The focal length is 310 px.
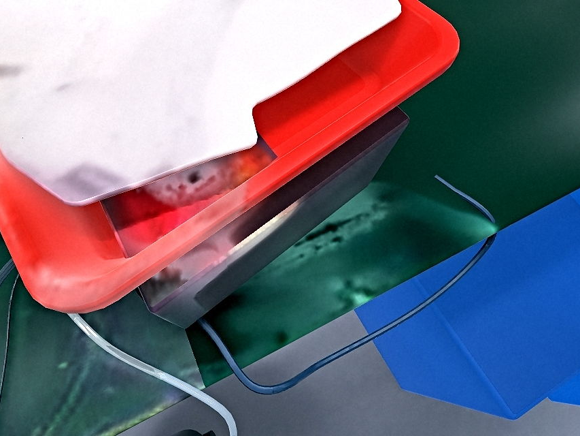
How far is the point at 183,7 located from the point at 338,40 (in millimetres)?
82

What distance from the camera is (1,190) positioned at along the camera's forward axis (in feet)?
0.38

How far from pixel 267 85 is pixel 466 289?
52.3 cm

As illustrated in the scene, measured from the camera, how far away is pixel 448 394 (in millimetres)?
603

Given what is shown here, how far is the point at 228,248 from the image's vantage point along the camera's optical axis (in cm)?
14.1

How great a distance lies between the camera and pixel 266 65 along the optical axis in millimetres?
151

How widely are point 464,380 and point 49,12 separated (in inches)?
26.35

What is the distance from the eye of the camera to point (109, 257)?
134mm

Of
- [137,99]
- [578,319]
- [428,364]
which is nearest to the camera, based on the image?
[137,99]

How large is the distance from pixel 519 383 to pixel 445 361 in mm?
103

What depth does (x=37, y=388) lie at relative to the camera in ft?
0.57

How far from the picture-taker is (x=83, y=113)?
133 mm

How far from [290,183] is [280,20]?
0.270 feet

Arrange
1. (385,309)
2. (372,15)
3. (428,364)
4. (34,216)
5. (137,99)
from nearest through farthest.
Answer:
(34,216)
(137,99)
(372,15)
(428,364)
(385,309)

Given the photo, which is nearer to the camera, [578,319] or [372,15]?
[372,15]

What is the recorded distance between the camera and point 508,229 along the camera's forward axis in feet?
1.92

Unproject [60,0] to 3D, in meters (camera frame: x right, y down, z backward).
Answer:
(-0.125, -0.118, -0.161)

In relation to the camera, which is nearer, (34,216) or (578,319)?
(34,216)

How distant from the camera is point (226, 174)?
157mm

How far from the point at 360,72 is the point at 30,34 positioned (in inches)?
7.07

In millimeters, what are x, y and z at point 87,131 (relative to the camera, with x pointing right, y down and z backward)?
(-89, -38, -130)

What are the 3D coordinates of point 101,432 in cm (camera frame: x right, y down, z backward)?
(-10.6, 12.0, -16.8)

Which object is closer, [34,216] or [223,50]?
[34,216]
